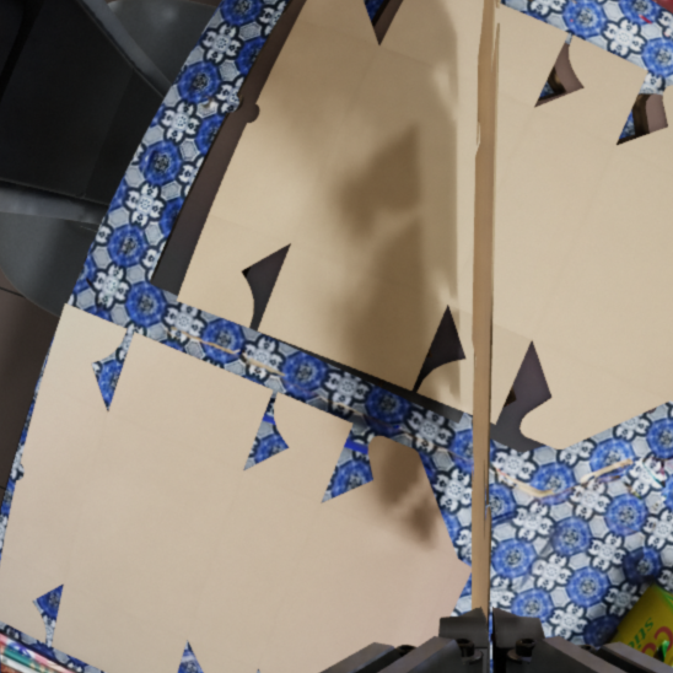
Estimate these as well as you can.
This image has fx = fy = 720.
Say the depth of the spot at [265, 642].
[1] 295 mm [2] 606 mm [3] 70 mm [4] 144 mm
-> 2
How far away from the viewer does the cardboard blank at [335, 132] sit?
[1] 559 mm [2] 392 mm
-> 1
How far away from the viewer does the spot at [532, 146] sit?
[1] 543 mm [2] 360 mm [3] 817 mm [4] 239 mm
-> 1
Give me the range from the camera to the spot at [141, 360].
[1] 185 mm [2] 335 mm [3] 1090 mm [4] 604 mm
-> 4
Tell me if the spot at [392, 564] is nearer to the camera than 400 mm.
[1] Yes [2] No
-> 2
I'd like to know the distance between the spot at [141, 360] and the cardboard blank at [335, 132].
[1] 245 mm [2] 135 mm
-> 1
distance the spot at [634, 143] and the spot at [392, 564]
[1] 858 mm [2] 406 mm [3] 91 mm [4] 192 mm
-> 2
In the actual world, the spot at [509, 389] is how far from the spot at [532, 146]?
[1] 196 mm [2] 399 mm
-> 1
